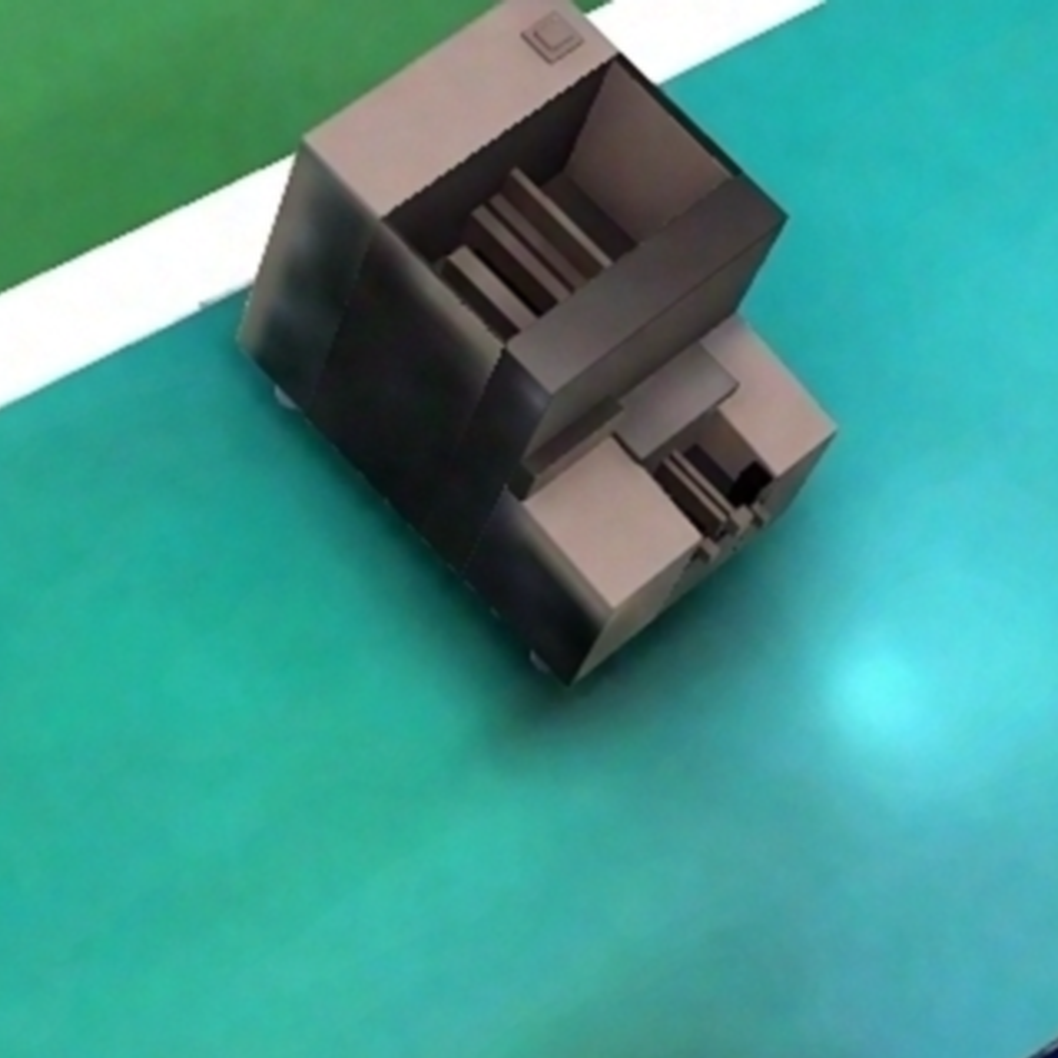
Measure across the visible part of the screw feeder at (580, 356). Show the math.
Actual span ≈ 21.3 cm
Edges: (342, 109), (753, 536)
Span in the image = √((753 - 342)² + (536 - 109)²) = 593 px
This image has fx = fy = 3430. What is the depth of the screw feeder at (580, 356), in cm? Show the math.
Depth = focal length × actual span / span in the image = 3430 × 21.3 / 593 = 123.2 cm
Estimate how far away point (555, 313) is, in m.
1.163
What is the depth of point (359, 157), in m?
1.171
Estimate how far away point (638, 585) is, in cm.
120.4
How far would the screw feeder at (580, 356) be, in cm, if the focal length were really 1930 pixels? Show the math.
Depth = focal length × actual span / span in the image = 1930 × 21.3 / 593 = 69.3 cm
